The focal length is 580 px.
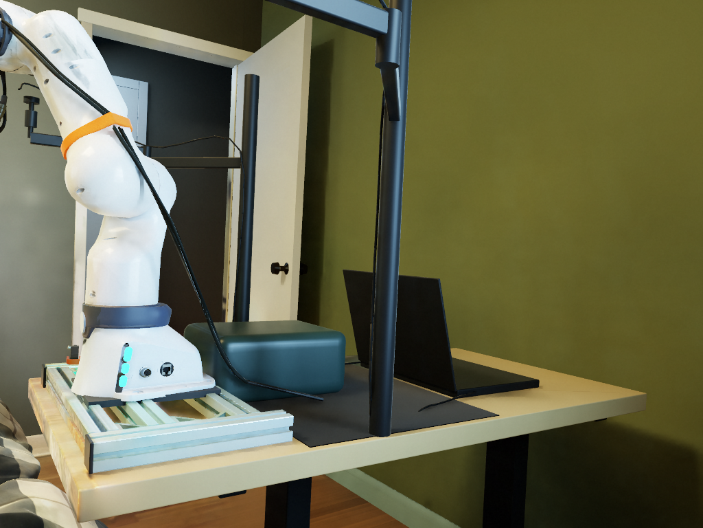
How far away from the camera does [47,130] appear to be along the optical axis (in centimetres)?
264.6

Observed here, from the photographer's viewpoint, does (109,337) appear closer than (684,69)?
Yes

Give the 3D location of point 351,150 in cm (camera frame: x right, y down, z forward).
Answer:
(-0.1, -49.4, 252.3)

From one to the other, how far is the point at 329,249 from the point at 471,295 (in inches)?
34.88

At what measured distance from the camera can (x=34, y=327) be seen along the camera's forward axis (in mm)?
2651

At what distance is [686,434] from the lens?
4.496ft

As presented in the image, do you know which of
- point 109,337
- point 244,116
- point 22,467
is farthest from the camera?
point 244,116

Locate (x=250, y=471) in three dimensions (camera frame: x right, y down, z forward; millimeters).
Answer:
(-133, 273, 764)

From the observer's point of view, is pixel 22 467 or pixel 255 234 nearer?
pixel 22 467

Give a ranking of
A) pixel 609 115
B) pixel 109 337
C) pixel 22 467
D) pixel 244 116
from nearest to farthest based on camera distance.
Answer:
pixel 109 337, pixel 22 467, pixel 244 116, pixel 609 115

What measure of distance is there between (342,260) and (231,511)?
1.099 m

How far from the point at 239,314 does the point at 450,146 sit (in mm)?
1054

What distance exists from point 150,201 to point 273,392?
1.320ft

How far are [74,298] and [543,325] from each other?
7.009 ft

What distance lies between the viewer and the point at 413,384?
125.6cm

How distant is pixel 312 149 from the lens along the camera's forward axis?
278.4cm

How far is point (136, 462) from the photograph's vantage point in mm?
726

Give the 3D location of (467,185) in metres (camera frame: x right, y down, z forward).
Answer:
(0.393, -0.263, 1.959)

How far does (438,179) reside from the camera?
207.6cm

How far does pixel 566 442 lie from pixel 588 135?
85.6 cm

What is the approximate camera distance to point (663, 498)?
141.0 centimetres

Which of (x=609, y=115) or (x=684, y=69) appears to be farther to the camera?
(x=609, y=115)

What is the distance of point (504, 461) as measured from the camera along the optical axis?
1.392 metres
